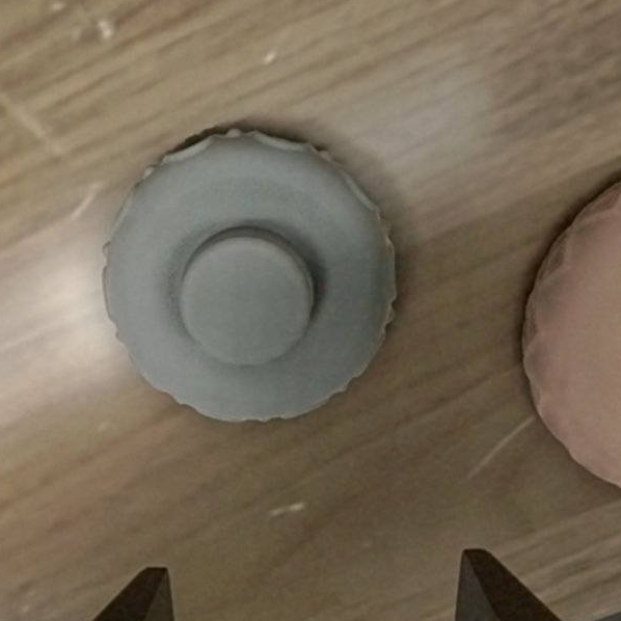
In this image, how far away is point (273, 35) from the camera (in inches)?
7.21

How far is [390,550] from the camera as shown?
213 millimetres

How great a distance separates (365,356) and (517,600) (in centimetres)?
9.9

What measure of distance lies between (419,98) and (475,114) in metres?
0.01

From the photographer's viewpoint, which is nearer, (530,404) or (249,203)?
(249,203)

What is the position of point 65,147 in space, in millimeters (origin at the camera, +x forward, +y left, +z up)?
(188, 52, 34)

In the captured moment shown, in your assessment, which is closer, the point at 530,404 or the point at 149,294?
the point at 149,294

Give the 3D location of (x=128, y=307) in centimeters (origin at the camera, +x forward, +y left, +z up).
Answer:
(17.9, 3.7, 0.0)

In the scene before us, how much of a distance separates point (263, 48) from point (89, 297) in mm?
65

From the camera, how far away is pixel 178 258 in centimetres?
17.6

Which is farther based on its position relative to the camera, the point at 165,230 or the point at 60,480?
the point at 60,480

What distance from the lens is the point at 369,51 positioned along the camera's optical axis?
0.18 meters

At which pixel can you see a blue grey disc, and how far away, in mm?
(234, 232), 171 mm

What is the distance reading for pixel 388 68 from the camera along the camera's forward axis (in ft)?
0.61

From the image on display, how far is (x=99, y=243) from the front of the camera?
0.19 metres

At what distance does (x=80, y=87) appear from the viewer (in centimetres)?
18.5

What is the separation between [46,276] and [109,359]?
0.91 inches

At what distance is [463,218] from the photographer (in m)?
0.19
